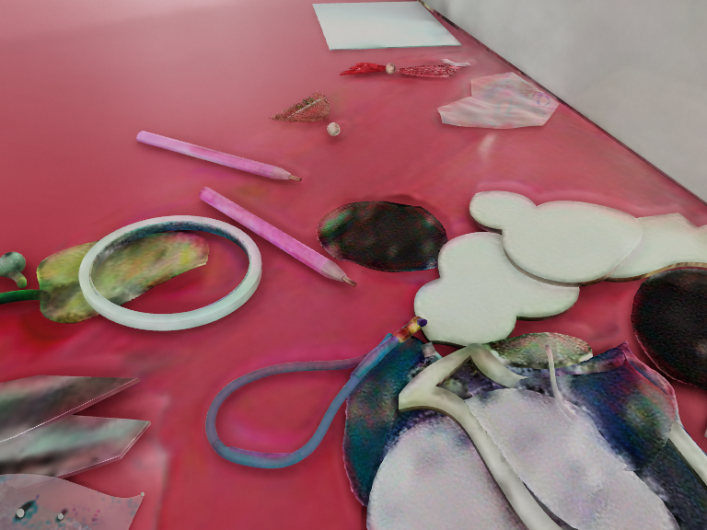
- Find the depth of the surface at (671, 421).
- 20.4 centimeters
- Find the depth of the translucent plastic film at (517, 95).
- 49.2 centimeters
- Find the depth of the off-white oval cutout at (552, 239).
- 31.0 centimeters
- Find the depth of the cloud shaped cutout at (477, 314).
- 26.4 centimeters
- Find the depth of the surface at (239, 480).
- 19.9 centimeters
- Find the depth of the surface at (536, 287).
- 28.1 centimeters
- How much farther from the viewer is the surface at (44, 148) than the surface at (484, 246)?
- 9.2 centimeters
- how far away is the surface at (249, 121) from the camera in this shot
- 44.3 centimeters
